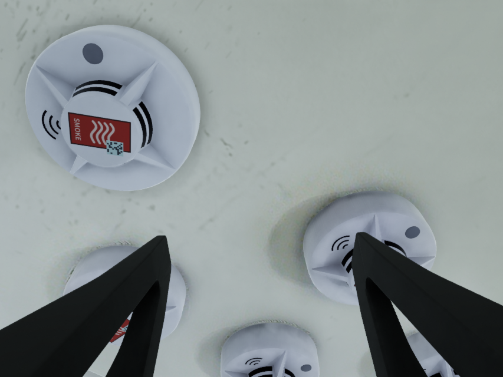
To point the jaws dead-on at the white smoke detector at (x=98, y=121), how much should they move horizontally and vertically in the gripper's own frame? A rough figure will do.
Move 8 cm left and 1 cm up.
Along the approach direction, how far is the point at (x=312, y=364) past the fingertips? A rough figure will do.
About 10 cm.
What left/right and up/down correction puts the point at (x=151, y=47) dead ahead of the jaws? A rough figure will do.
You'd go 6 cm left and 5 cm up.
Under 10 cm from my fingertips to the point at (x=37, y=122)?
No.
Give me the depth of the white smoke detector at (x=98, y=121). A rough figure will do.
I'd say 18 cm.
Does the point at (x=312, y=364) lie left or right of the jaws?
The answer is right.
Robot, how far up or down in your own frame do you need to shift to line up with the point at (x=312, y=364)? A rough figure will do.
Looks like 23 cm down.
